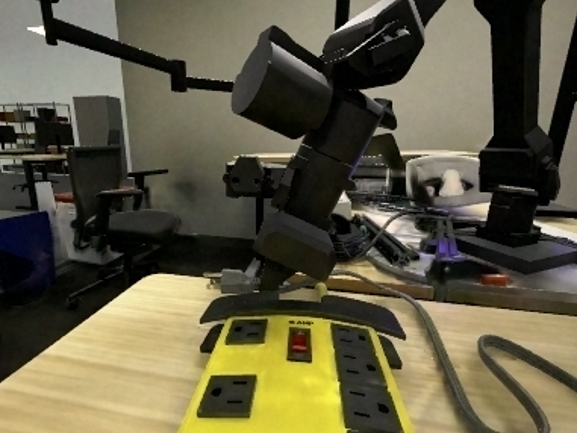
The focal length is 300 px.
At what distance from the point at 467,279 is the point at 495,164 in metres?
0.187

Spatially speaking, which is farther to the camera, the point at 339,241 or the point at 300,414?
the point at 339,241

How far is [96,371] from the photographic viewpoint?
0.218 m

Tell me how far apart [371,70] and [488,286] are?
32.7 cm

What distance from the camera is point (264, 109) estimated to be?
0.219 m

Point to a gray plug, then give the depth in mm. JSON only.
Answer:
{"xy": [238, 283], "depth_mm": 317}

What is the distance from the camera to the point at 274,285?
1.015ft

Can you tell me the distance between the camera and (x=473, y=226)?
603 millimetres

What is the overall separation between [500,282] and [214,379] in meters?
0.390

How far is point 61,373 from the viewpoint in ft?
0.704

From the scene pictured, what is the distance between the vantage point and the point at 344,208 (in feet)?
1.626

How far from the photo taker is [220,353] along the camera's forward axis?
0.194 meters

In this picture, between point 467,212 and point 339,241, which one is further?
point 467,212

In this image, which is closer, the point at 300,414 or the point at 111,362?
the point at 300,414

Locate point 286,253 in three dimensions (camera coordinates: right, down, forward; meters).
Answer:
(-0.002, 0.027, 0.218)

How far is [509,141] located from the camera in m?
0.449

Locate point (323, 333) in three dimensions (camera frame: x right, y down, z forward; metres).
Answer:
(0.024, 0.083, 0.213)

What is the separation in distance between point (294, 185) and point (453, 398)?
20.0cm
